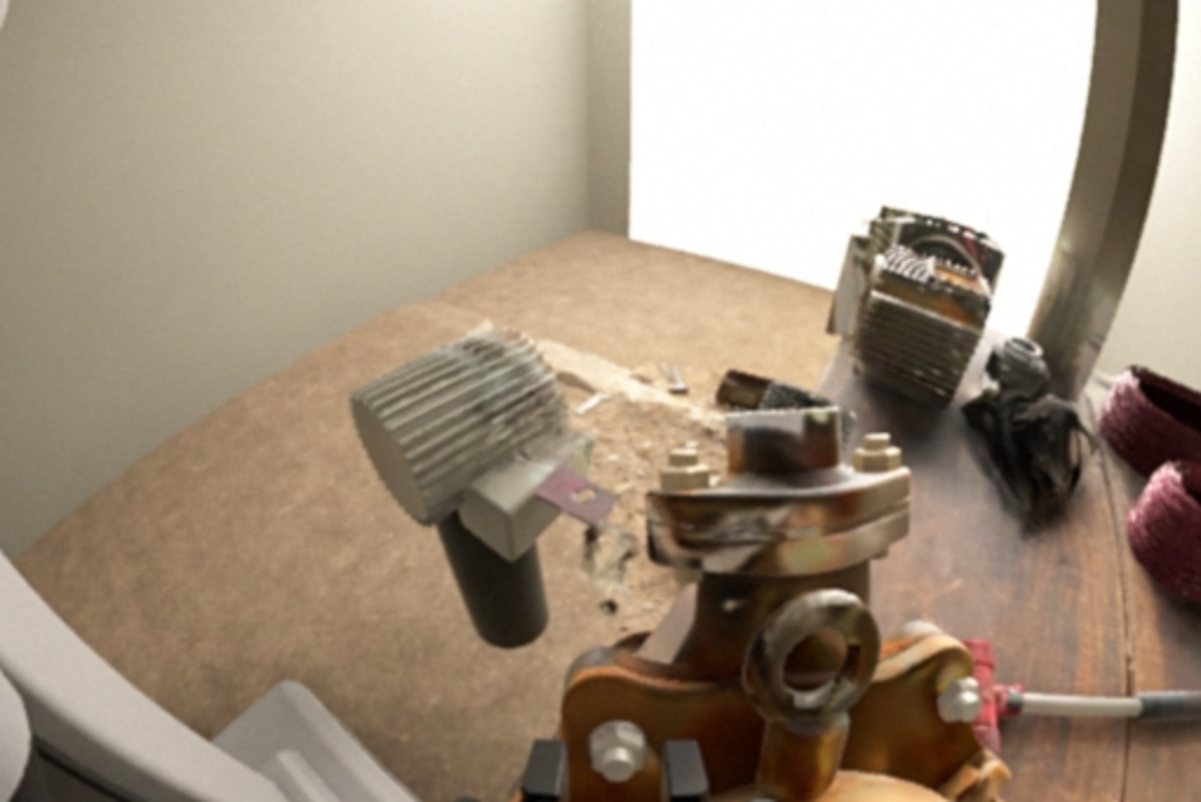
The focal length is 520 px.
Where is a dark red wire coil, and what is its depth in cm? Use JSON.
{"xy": [1195, 520], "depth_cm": 25.9}
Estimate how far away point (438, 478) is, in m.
0.722
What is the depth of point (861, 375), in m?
0.566
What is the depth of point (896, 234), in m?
0.555
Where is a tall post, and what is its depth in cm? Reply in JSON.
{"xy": [1112, 163], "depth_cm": 37.9}
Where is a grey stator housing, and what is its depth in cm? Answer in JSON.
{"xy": [908, 330], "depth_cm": 48.3}
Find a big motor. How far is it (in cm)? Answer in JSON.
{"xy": [506, 483], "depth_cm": 77.1}
